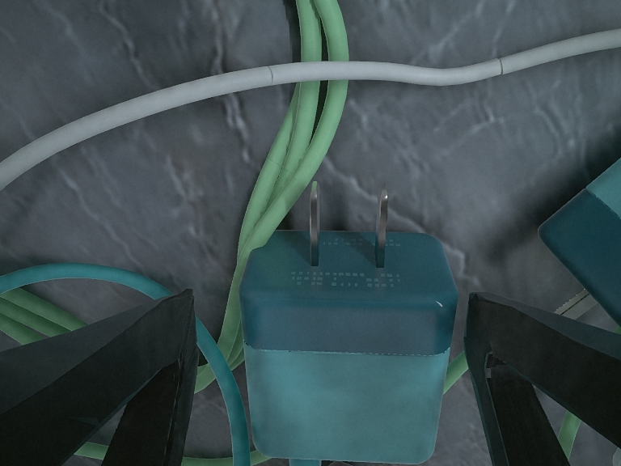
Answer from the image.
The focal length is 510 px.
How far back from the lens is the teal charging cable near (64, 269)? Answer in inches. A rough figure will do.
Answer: ~5 in
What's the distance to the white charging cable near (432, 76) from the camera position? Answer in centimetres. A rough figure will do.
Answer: ~9 cm
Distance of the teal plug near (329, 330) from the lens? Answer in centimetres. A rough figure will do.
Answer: ~9 cm
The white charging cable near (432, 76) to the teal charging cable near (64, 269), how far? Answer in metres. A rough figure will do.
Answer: ~0.09 m
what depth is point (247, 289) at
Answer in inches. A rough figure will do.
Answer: ~4 in
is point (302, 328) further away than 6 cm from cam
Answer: yes
